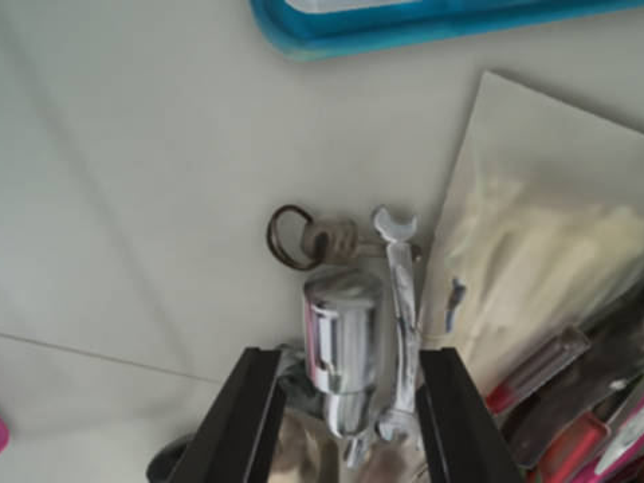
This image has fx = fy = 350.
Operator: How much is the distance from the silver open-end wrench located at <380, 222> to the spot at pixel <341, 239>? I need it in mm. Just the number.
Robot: 17
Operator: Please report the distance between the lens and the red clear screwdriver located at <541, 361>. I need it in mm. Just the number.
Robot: 135
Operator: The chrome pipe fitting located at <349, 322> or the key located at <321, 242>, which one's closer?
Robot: chrome pipe fitting
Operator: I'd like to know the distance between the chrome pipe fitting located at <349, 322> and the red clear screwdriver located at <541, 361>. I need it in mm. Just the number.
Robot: 85
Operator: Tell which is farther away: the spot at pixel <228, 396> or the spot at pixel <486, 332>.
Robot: spot at pixel <486, 332>
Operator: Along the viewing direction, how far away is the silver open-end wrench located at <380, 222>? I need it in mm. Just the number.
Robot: 134
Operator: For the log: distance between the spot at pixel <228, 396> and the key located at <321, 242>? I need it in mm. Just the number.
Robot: 64
